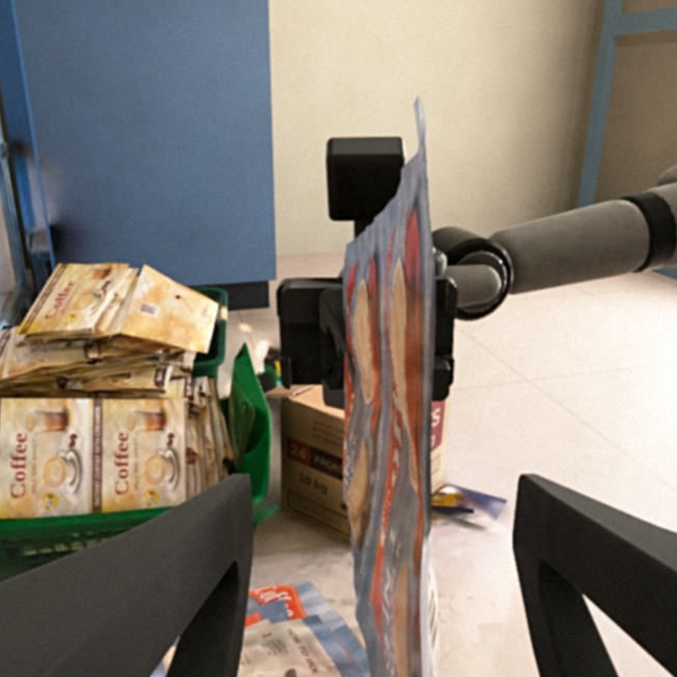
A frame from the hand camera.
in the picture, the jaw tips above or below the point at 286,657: above
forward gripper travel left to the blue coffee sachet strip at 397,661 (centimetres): 1.0
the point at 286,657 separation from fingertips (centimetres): 29.1
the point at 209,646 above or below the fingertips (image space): below
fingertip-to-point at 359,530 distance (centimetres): 13.9
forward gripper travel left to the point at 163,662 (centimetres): 17.8
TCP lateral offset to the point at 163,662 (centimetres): 10.5 to the left
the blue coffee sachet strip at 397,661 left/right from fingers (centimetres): 0.4 to the right
